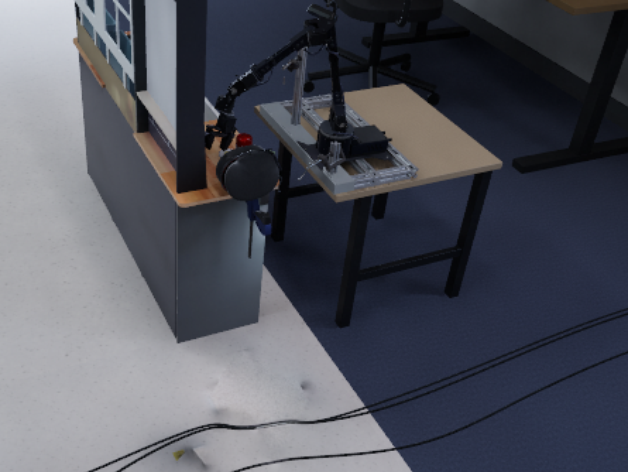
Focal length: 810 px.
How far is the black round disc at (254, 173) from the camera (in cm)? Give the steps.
Real span ≈ 16.8 cm
Edges: (216, 173), (280, 173)
Apparent span = 280 − 216 = 64 px
Distance = focal length × real span / apparent span = 810 × 16.8 / 64 = 212.6 cm
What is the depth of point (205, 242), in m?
2.236
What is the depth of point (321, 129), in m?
2.226
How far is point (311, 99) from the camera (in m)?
2.550
